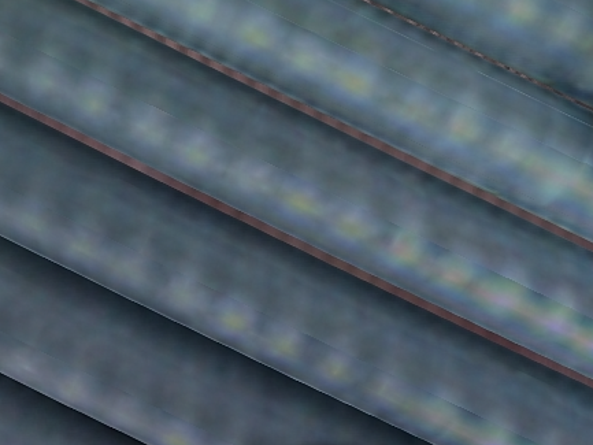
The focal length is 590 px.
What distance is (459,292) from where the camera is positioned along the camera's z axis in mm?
90

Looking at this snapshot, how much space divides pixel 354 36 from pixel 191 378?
53 millimetres

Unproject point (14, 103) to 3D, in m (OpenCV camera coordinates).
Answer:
(-0.043, -0.018, 0.084)

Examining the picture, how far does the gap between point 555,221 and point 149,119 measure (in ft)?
0.204

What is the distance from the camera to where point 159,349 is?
8.7 cm

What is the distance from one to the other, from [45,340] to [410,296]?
2.12 inches

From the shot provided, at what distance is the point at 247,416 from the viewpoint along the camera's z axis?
0.089 meters

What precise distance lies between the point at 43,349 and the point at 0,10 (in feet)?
0.156

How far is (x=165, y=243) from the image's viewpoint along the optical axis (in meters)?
0.083

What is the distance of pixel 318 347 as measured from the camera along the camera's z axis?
87 millimetres

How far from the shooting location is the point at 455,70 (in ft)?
0.271

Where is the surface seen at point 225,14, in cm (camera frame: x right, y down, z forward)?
(-1.0, -2.9, 7.7)

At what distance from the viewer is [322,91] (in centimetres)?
8.3

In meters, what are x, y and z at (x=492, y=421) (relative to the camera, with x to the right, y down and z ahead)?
(0.027, 0.026, 0.092)

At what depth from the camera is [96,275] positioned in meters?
0.085

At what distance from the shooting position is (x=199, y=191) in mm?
90
